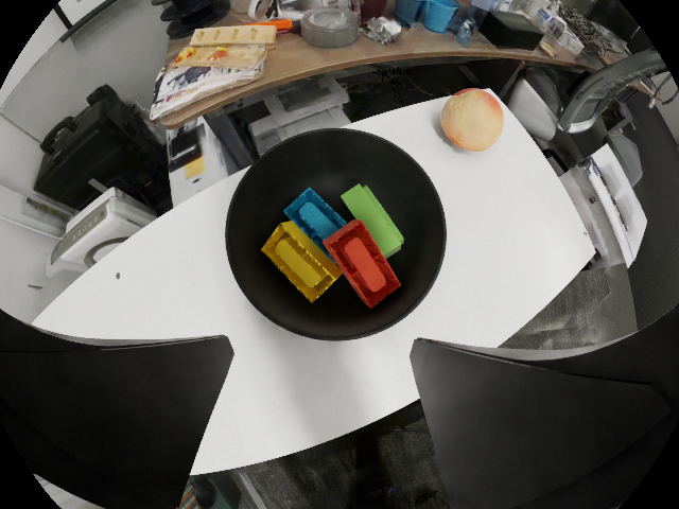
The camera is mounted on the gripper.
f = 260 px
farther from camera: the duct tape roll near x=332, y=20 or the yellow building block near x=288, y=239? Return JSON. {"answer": "duct tape roll"}
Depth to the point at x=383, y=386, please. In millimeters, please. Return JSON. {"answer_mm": 222}
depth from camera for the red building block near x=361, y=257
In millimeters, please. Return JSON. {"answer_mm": 195}
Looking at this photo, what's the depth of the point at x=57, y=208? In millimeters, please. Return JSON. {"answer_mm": 616}
